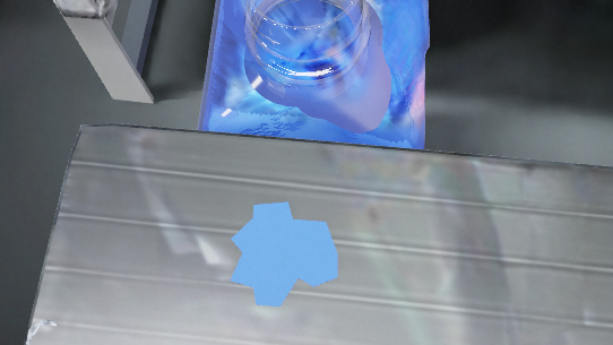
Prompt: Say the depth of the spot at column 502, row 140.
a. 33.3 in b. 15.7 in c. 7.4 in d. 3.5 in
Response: b.

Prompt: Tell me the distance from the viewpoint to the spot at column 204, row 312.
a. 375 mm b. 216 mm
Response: b.

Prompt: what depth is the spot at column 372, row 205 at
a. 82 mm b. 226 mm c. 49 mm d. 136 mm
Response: b.

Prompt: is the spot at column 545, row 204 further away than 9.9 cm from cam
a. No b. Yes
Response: b.

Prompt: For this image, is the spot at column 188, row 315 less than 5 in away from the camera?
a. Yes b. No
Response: b.

